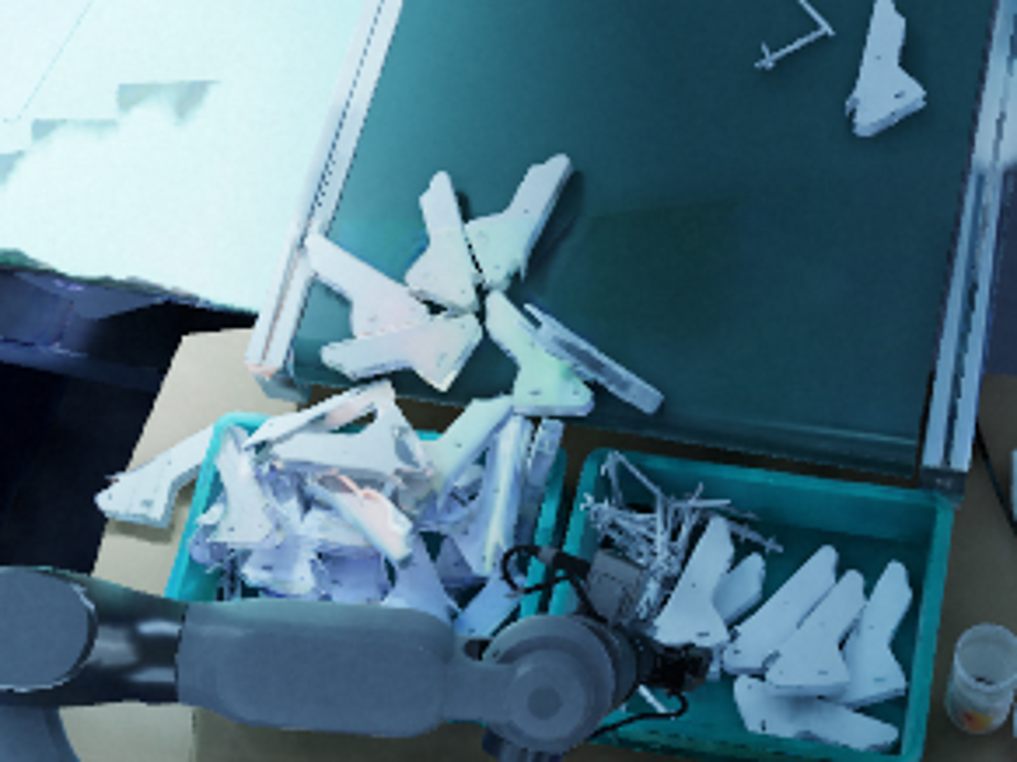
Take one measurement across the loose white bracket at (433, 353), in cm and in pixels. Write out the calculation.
Physical size ≈ 12.7 cm
Opposite edges: (353, 378), (478, 340)
Size in the image = √((478 − 353)² + (378 − 340)²) = 131 px
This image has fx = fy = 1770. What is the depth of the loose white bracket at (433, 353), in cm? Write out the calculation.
Distance from the camera = focal length × physical size / size in the image = 1770 × 12.7 / 131 = 171.6 cm
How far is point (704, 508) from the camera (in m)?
1.664
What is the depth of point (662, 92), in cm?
176.5
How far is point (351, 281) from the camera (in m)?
1.686
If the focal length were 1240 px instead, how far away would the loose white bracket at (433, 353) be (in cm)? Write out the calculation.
Distance from the camera = focal length × physical size / size in the image = 1240 × 12.7 / 131 = 120.2 cm
